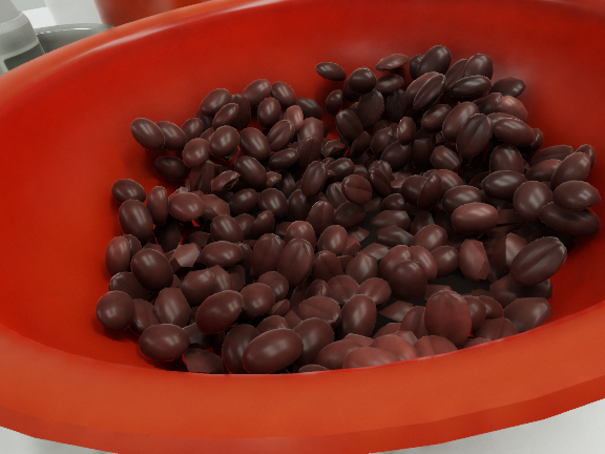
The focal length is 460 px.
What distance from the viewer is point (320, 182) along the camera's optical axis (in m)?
0.128

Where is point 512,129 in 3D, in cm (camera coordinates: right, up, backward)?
(5.2, 2.4, -11.3)

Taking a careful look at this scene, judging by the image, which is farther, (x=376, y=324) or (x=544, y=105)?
(x=544, y=105)

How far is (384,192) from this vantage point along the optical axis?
131mm

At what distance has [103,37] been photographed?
0.456 ft

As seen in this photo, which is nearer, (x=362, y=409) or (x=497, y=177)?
(x=362, y=409)

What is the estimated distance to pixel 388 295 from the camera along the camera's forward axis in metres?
0.104

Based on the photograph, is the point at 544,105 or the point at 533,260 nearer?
the point at 533,260

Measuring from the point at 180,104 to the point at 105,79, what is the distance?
2.4cm

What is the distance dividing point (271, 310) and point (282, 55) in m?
0.102

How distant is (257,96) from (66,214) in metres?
0.071

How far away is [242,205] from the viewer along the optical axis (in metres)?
0.136

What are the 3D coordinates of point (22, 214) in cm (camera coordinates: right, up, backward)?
(-6.1, 0.3, -10.5)

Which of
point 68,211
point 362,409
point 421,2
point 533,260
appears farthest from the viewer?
point 421,2

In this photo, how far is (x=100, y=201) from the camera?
12.7cm

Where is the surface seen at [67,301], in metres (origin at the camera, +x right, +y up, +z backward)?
(-0.046, -0.015, -0.095)

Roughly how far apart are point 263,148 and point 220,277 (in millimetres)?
49

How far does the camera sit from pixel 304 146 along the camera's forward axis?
144 millimetres

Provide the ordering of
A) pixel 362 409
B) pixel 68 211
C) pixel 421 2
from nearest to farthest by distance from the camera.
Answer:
pixel 362 409 → pixel 68 211 → pixel 421 2

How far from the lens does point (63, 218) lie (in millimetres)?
114

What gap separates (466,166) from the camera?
0.138 m

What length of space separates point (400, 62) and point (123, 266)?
0.103m
